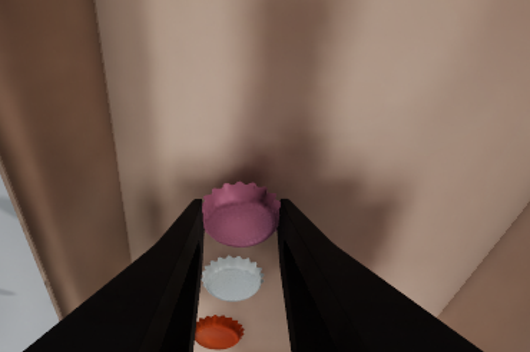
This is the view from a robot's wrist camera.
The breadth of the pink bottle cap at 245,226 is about 0.03 meters.
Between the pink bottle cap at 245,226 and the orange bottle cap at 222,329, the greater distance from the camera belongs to the orange bottle cap.
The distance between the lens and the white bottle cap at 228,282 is 0.14 meters.
